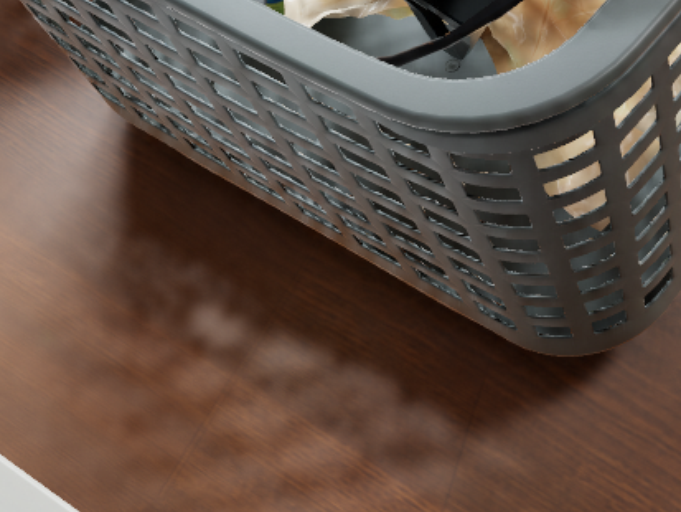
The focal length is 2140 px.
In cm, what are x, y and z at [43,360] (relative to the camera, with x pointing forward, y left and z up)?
(106.9, 14.5, -5.1)

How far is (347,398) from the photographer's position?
3.324 feet

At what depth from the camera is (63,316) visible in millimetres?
1080

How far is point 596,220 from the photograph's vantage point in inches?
33.27

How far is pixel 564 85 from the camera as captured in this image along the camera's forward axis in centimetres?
72.8

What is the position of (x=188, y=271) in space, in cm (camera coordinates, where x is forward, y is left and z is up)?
(107.5, 7.5, -0.8)

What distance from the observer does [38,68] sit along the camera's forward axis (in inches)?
46.15

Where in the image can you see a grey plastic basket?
[216, 86]

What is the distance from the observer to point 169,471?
1.017 metres

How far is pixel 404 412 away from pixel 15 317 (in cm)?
21.4

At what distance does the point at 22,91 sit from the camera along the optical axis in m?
1.166

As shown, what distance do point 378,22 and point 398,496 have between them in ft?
0.843

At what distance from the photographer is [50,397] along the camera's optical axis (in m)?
1.056
